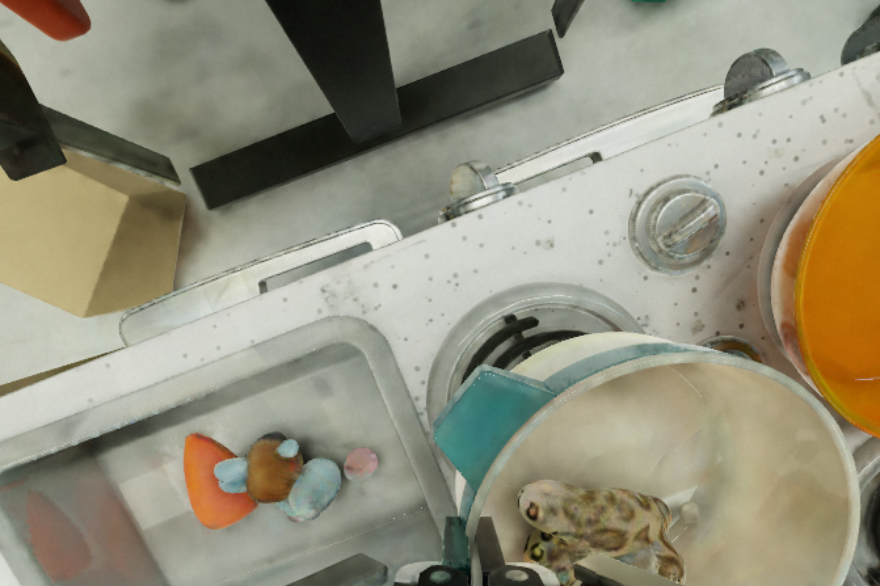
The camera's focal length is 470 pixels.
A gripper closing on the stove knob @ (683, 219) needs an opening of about 3.7cm.
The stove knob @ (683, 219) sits 24.3cm from the camera.
